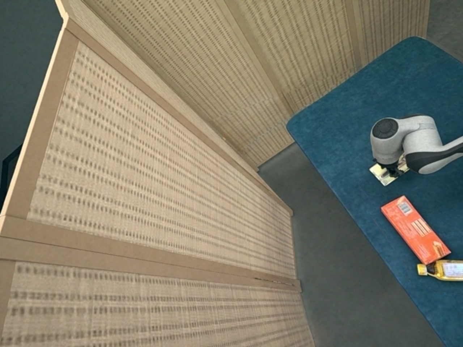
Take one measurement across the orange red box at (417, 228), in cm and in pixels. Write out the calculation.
Physical size: about 9.2 cm
Opposite edges: (404, 239), (425, 222)
Size in pixels = sqrt((425 - 404)^2 + (239 - 222)^2) = 27 px
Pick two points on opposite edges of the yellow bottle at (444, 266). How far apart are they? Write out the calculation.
Physical size: about 6.3 cm
Opposite edges: (444, 259), (444, 280)
Size in pixels = 280 - 259 = 21 px
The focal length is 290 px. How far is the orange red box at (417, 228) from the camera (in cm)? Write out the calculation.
Distance from the camera = focal length * physical size / size in pixels = 290 * 9.2 / 27 = 98.8 cm
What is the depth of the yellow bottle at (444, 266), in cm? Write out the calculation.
Distance from the camera = focal length * physical size / size in pixels = 290 * 6.3 / 21 = 87.0 cm
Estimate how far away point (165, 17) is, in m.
1.179
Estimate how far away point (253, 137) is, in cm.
197.9
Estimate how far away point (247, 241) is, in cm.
127.2
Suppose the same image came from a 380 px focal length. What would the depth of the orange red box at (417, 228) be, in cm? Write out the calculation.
Distance from the camera = focal length * physical size / size in pixels = 380 * 9.2 / 27 = 129.5 cm
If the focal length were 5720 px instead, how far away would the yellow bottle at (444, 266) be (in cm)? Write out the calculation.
Distance from the camera = focal length * physical size / size in pixels = 5720 * 6.3 / 21 = 1716.0 cm
